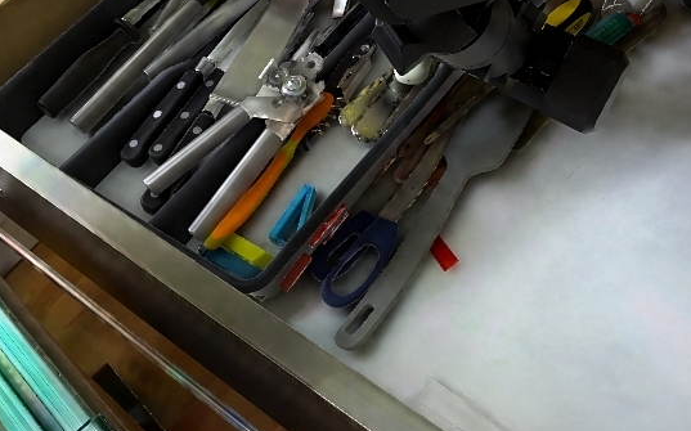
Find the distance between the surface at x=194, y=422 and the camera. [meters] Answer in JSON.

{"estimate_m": 1.337}

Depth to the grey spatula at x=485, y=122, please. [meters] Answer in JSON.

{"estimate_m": 0.661}

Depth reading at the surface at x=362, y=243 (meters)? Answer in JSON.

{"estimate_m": 0.607}

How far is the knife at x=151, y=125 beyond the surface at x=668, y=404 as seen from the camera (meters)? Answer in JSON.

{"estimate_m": 0.177}

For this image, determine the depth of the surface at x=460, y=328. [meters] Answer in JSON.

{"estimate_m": 0.576}

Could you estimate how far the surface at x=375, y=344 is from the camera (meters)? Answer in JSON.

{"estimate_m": 0.581}

